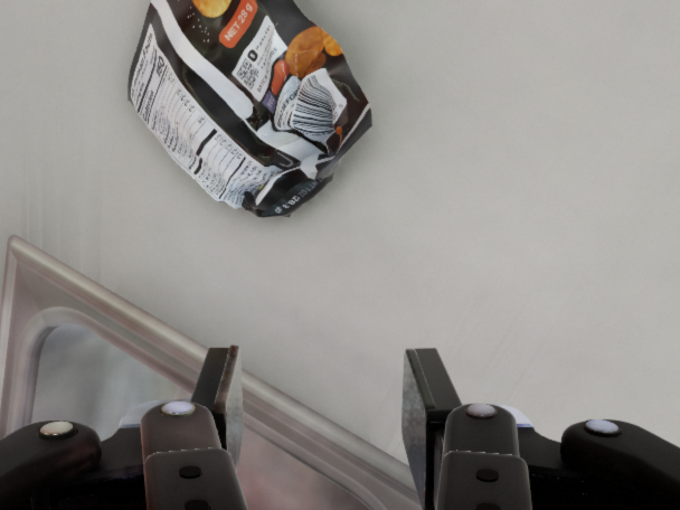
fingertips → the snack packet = 23.7 cm.
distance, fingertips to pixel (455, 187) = 21.2 cm.
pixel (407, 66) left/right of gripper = Right.
